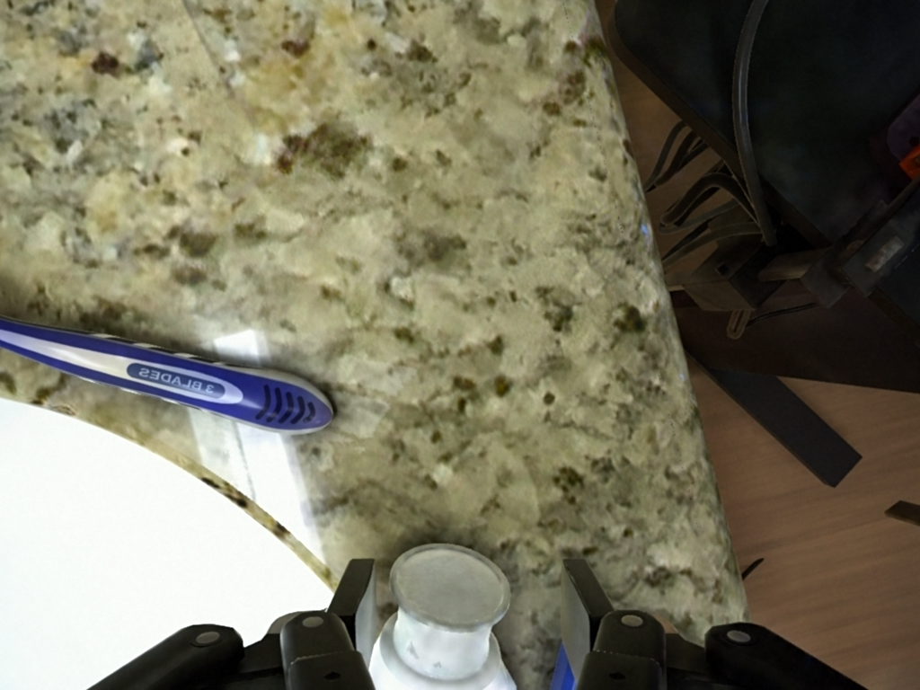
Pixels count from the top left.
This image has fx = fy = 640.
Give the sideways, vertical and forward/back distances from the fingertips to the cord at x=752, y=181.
Right: 138 mm, then up: 143 mm, then forward: 137 mm.

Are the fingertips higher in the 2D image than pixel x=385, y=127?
No.

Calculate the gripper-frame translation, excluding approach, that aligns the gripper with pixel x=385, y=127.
Left: 24 mm, then up: 131 mm.

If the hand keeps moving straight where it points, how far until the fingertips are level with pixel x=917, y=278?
About 142 mm.

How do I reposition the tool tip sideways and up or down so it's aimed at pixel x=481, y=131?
Right: 4 mm, then up: 129 mm.

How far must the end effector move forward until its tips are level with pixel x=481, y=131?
About 21 mm.

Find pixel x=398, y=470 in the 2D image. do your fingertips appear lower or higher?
Lower.

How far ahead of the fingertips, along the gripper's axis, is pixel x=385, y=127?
About 20 mm.

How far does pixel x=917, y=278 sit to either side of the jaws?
Right: 222 mm.

